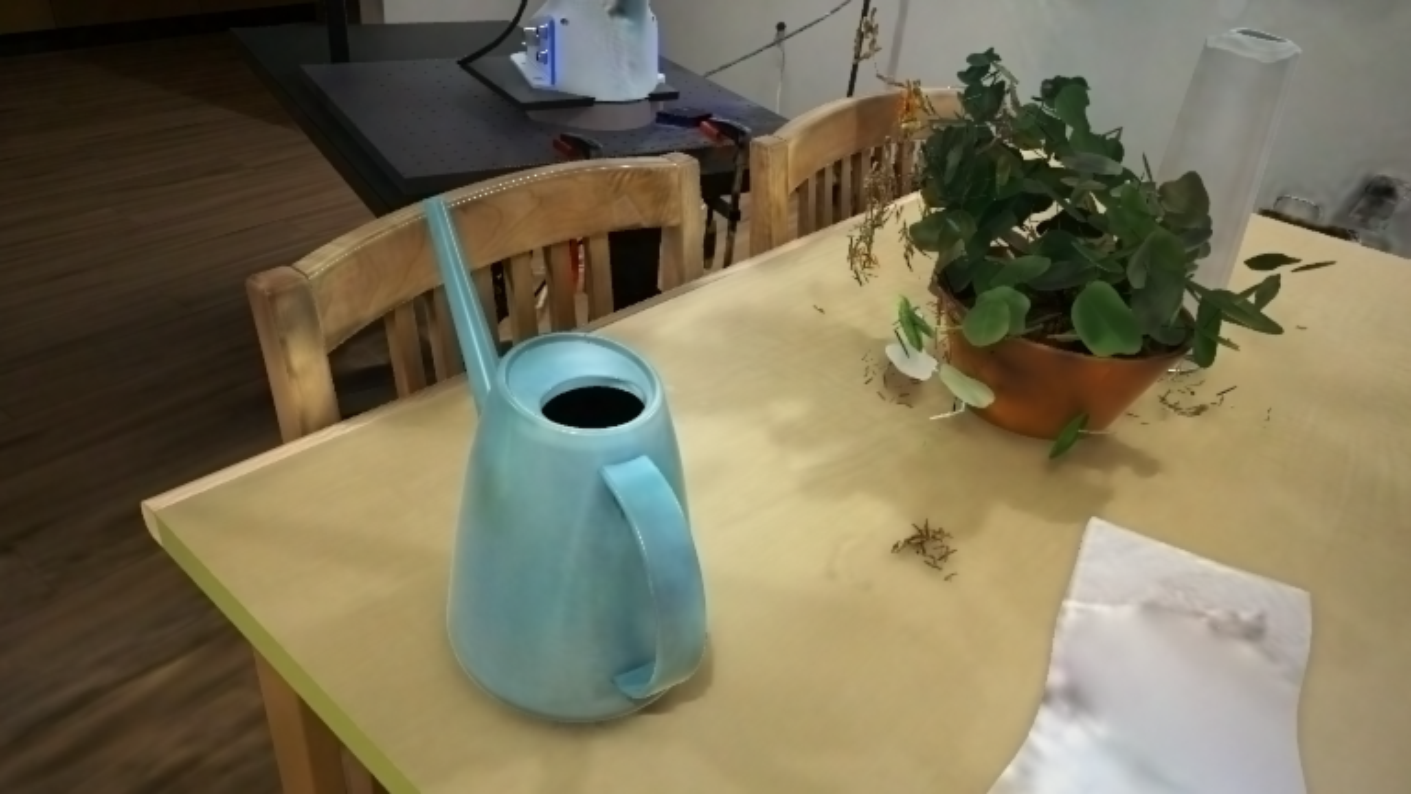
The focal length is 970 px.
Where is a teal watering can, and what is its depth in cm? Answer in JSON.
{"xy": [555, 416], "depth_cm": 54.8}
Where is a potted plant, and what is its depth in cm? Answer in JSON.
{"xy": [1068, 375], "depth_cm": 71.4}
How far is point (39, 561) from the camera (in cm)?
156.8
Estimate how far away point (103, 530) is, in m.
1.642
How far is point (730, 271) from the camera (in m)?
1.004
